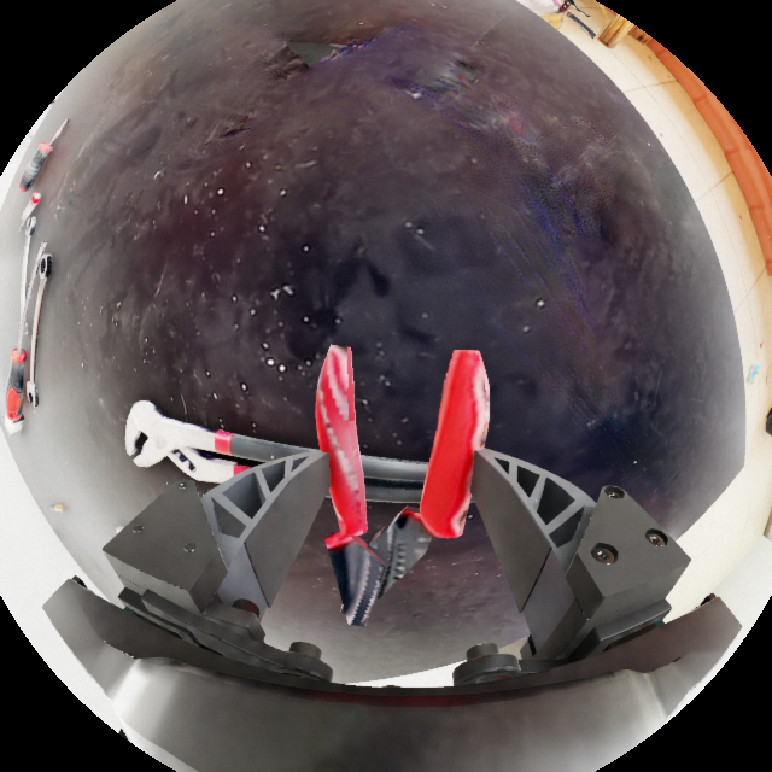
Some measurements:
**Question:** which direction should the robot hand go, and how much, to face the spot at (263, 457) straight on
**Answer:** 7.4 centimeters to the left and 1.6 centimeters down.

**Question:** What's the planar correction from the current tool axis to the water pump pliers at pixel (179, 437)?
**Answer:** 13.8 centimeters to the left and 1.1 centimeters down.

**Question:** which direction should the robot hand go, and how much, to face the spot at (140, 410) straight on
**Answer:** 17.6 centimeters to the left and 0.4 centimeters up.

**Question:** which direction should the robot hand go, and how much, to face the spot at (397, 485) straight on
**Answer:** 0.1 centimeters to the left and 2.8 centimeters down.

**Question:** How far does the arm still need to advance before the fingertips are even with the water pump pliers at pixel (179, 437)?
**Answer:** 2.8 centimeters.

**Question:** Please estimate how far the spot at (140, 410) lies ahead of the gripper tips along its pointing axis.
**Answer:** 3.1 centimeters.

